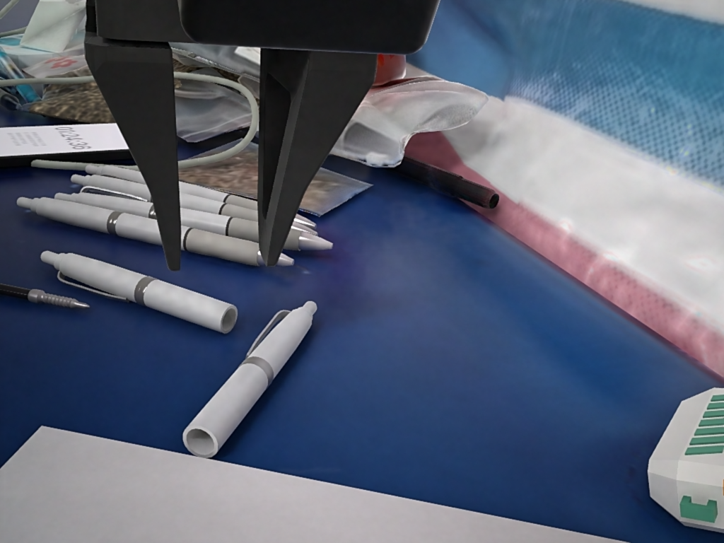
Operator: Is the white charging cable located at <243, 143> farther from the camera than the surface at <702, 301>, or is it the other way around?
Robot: white charging cable located at <243, 143>
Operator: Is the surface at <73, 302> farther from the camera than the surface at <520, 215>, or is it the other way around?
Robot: surface at <520, 215>
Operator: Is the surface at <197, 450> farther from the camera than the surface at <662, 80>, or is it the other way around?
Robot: surface at <662, 80>
